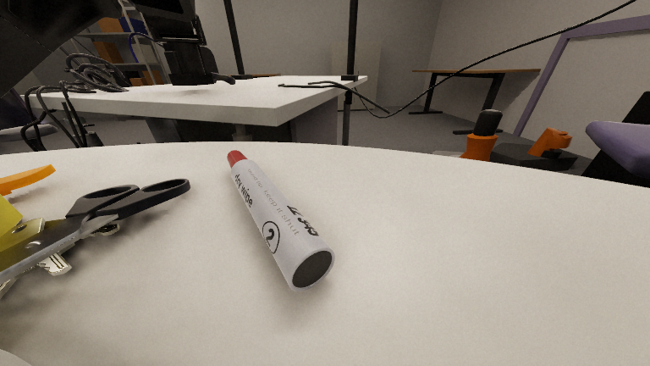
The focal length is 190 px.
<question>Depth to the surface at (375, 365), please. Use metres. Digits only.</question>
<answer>0.052</answer>
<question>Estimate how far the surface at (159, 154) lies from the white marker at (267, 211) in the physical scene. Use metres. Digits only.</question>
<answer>0.180</answer>
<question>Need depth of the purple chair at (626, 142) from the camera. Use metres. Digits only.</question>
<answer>0.624</answer>
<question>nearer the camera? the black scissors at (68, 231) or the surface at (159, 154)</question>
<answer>black scissors at (68, 231)</answer>
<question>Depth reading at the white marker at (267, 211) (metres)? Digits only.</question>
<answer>0.082</answer>
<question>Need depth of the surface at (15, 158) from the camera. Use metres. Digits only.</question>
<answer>0.183</answer>
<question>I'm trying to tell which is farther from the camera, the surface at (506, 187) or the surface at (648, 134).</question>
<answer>surface at (648, 134)</answer>
